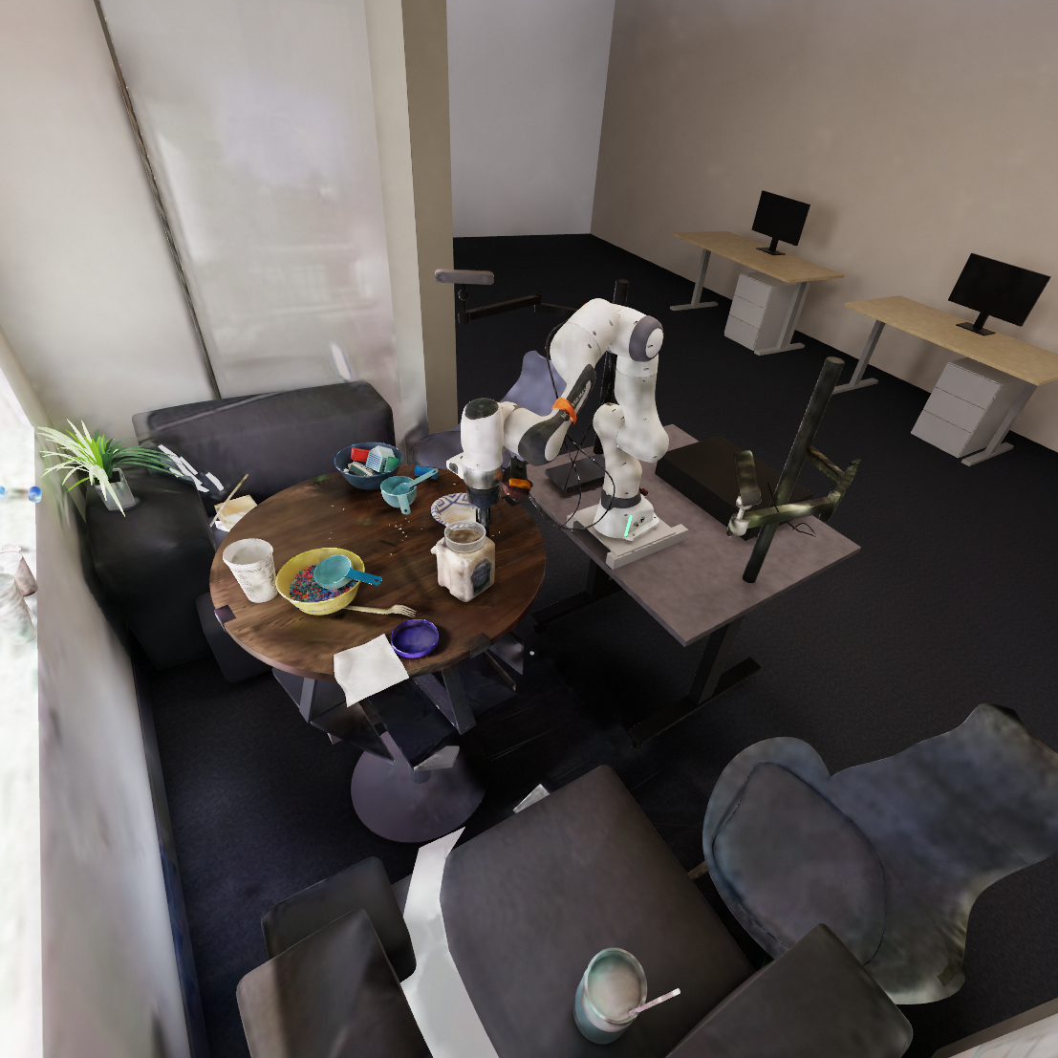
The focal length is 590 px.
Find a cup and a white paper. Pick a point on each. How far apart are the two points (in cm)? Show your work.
Cup: at (246, 568), depth ≈ 118.4 cm
White paper: at (362, 660), depth ≈ 116.7 cm
Offset in the image plane ≈ 30.1 cm
Depth offset = 118.4 - 116.7 = 1.7 cm
Total distance = √(offset in the image plane² + depth offset²) = √(30.1² + 1.7²) = 30.1 cm
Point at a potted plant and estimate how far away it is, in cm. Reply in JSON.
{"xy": [95, 459], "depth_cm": 208.1}
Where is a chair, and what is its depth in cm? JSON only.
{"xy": [896, 879], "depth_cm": 159.0}
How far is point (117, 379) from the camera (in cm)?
233.3
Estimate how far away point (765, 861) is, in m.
1.610
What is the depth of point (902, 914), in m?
1.526
